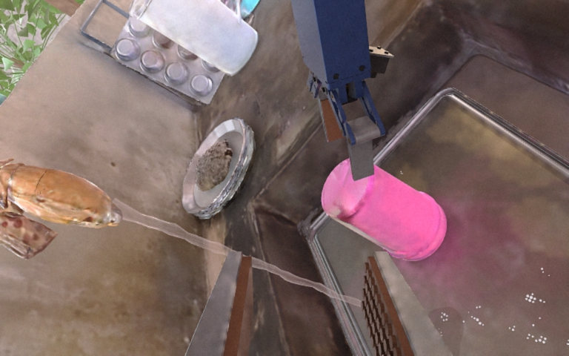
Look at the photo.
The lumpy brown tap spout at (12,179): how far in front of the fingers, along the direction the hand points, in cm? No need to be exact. approx. 10 centimeters
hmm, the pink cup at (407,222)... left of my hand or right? right
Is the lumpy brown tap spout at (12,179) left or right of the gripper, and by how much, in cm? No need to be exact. 16 centimeters to the left
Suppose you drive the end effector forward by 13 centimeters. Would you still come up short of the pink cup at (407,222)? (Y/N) Y
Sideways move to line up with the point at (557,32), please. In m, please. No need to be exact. 0.25 meters to the right
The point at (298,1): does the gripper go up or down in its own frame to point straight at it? up
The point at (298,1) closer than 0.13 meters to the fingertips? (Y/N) N
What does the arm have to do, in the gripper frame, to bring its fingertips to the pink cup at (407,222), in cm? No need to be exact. 13 centimeters to the right, 13 centimeters down, 30 centimeters forward
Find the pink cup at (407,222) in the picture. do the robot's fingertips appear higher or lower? lower
